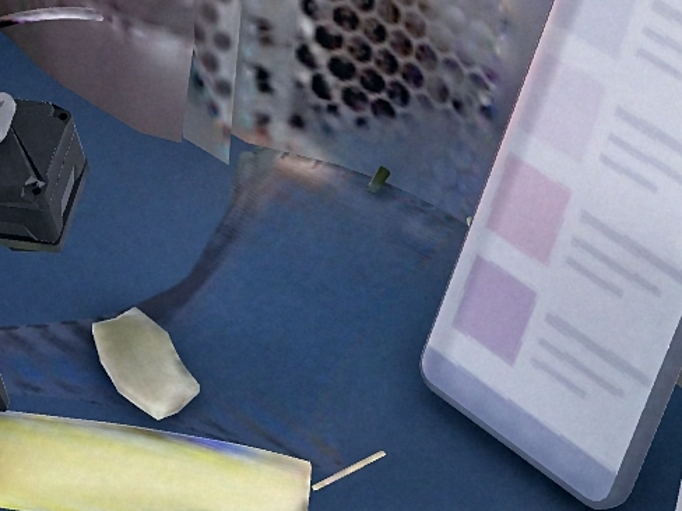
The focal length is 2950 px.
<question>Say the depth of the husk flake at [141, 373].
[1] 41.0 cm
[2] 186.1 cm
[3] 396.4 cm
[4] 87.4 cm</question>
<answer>[4]</answer>
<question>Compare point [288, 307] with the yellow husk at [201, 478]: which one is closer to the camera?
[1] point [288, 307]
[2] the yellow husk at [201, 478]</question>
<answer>[2]</answer>
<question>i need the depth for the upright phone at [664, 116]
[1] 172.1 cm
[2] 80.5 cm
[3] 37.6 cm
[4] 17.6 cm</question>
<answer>[2]</answer>
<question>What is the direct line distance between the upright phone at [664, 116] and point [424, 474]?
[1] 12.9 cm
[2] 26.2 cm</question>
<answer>[1]</answer>
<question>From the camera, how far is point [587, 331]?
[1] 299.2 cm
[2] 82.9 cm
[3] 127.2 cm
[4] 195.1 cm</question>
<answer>[2]</answer>
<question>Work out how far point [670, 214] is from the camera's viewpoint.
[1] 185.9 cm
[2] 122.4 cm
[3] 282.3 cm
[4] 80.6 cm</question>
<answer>[4]</answer>
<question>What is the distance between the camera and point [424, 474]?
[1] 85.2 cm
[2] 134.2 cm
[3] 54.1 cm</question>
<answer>[1]</answer>
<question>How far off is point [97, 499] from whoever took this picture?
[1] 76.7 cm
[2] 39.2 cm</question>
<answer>[1]</answer>
